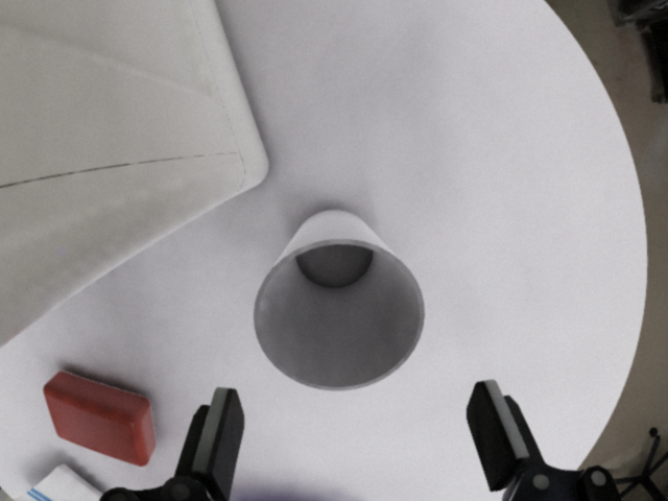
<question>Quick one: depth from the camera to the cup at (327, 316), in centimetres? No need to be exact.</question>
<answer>20 cm</answer>
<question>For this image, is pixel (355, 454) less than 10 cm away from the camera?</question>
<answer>no</answer>
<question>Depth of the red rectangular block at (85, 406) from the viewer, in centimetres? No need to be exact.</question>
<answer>23 cm</answer>
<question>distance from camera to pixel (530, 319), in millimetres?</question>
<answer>255 mm</answer>
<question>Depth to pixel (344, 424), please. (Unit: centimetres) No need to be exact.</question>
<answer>28 cm</answer>
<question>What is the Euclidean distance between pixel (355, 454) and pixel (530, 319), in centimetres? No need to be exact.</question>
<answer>18 cm</answer>
